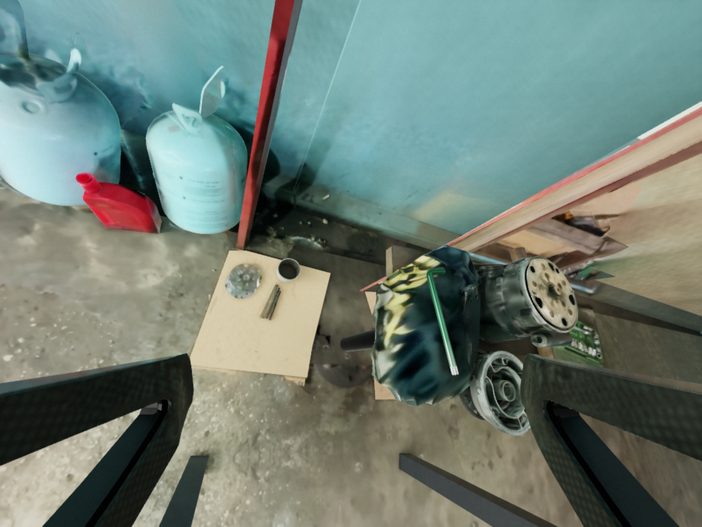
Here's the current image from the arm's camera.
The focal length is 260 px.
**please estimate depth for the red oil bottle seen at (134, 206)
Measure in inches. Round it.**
26in

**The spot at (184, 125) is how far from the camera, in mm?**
576mm

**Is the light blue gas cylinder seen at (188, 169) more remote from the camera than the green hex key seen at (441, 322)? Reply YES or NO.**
YES

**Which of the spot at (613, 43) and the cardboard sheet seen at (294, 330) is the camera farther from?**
The cardboard sheet seen at (294, 330)

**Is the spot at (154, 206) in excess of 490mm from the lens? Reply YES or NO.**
YES

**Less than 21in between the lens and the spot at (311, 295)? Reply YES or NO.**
NO

